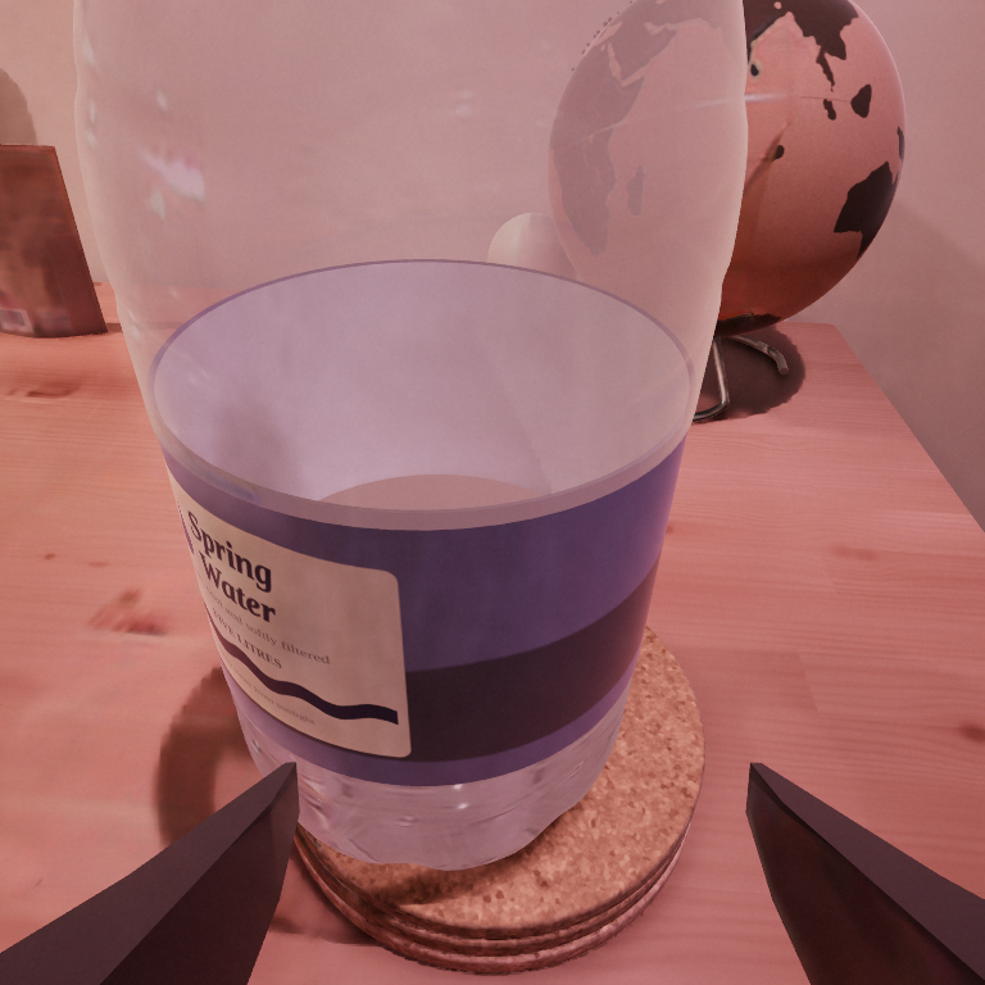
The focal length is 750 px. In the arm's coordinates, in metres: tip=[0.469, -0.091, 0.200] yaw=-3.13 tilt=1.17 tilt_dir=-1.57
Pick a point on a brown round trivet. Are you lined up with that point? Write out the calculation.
Brown round trivet: at (505, 966)
Spot straight below the gripper: below the picture
Gap right in the picture: about 0.004 m
Gap up in the picture: about 0.037 m
Picture right, in the arm's axes = (cos(yaw), sin(yaw)) = (cos(-3.13), sin(-3.13)) = (-1.000, -0.012)
Picture up, in the arm's axes = (-sin(yaw), cos(yaw)) = (0.012, -1.000)
Move = gap right * picture right + gap up * picture up = 0.004 * (-1.000, -0.012) + 0.037 * (0.012, -1.000) = (-0.004, -0.037) m
New position = tip + move = (0.469, -0.091) + (-0.004, -0.037) = (0.465, -0.128) m
Distance to move = sqrt((-0.004)^2 + (-0.037)^2) = 0.037 m
Lined up (within 0.02 m)? 0.037 >= 0.02, so no
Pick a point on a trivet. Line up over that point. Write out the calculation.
Trivet: at (589, 925)
Spot straight below the gripper: below the picture
Gap right in the picture: about 0.034 m
Gap up in the picture: about 0.046 m
Picture right, in the arm's axes = (cos(yaw), sin(yaw)) = (cos(-3.13), sin(-3.13)) = (-1.000, -0.012)
Picture up, in the arm's axes = (-sin(yaw), cos(yaw)) = (0.012, -1.000)
Move = gap right * picture right + gap up * picture up = 0.034 * (-1.000, -0.012) + 0.046 * (0.012, -1.000) = (-0.033, -0.046) m
New position = tip + move = (0.469, -0.091) + (-0.033, -0.046) = (0.436, -0.137) m
Distance to move = sqrt((-0.033)^2 + (-0.046)^2) = 0.057 m
Already lined up (within 0.02 m)? 0.057 >= 0.02, so no
